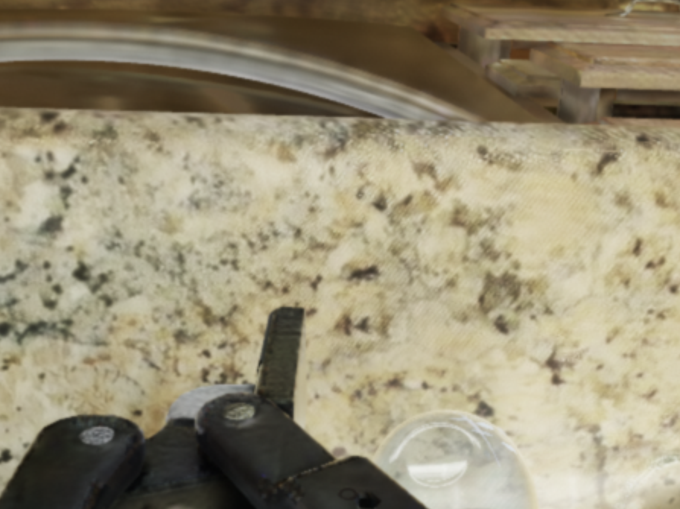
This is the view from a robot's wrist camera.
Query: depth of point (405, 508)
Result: ~88 mm
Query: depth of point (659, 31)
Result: ~891 mm
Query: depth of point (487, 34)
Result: ~874 mm
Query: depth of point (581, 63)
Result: ~601 mm
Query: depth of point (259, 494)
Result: ~99 mm
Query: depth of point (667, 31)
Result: ~892 mm
